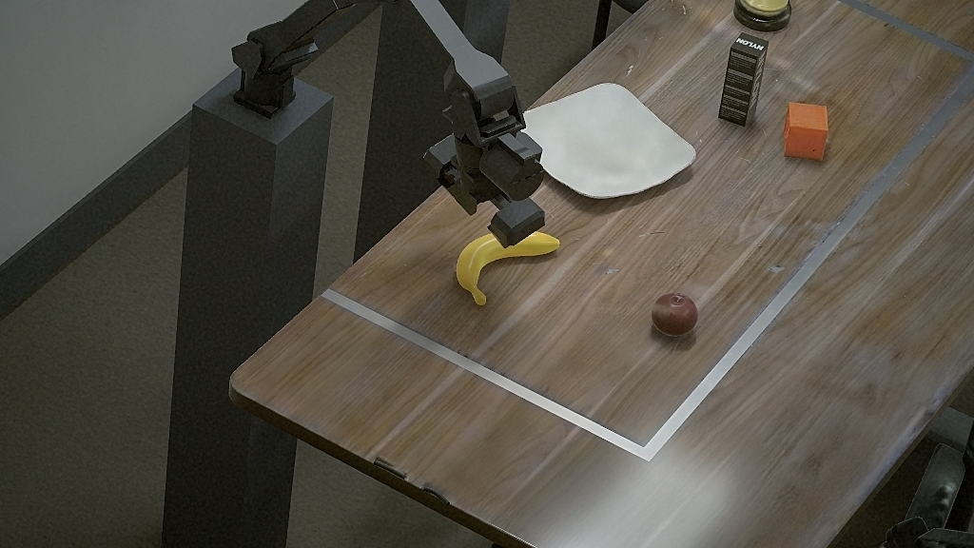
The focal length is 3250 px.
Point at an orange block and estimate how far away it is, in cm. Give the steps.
Location: (800, 130)
Edges: (802, 158), (808, 104)
Apparent size = √((808 − 802)² + (158 − 104)²) = 54 px
Real size ≈ 7.6 cm
Depth = focal length × real size ÷ apparent size = 3250 × 7.6 ÷ 54 = 457.4 cm
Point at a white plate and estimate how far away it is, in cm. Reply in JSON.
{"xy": [616, 138], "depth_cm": 449.1}
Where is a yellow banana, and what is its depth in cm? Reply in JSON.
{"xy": [479, 250], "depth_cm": 423.3}
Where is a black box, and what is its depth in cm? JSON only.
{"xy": [740, 67], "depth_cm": 448.6}
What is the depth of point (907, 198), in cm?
447.2
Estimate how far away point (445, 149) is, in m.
4.20
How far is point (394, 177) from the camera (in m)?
5.04
